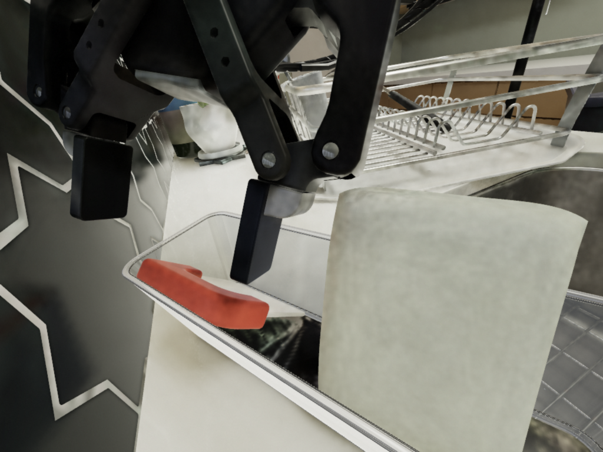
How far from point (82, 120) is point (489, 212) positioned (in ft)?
0.507

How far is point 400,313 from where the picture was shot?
3.19 inches

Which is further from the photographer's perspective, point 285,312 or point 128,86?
point 285,312

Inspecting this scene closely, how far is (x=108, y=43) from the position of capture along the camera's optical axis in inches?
3.27

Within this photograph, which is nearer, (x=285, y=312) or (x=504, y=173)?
(x=285, y=312)

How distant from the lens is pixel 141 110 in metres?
0.112

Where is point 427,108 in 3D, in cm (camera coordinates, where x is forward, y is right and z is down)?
(26.6, 14.0, -13.0)

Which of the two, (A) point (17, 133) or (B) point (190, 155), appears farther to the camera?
(B) point (190, 155)

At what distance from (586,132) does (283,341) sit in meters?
0.560

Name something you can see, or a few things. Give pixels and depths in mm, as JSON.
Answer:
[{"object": "black-handled utensil", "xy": [394, 96], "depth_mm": 427}, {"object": "metal dish rack", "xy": [489, 56], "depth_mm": 239}, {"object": "plant pot saucer", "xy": [204, 156], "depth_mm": 544}, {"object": "star-shaped slab", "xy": [224, 159], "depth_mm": 528}]

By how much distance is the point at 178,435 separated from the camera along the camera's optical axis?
0.389 feet

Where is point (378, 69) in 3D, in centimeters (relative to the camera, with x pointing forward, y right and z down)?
(6.2, 2.0, -4.0)

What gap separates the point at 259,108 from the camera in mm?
72

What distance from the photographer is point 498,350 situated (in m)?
0.071

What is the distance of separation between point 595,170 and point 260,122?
1.564 ft

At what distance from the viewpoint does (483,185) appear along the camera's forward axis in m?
0.312

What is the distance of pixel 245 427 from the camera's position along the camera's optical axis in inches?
4.61
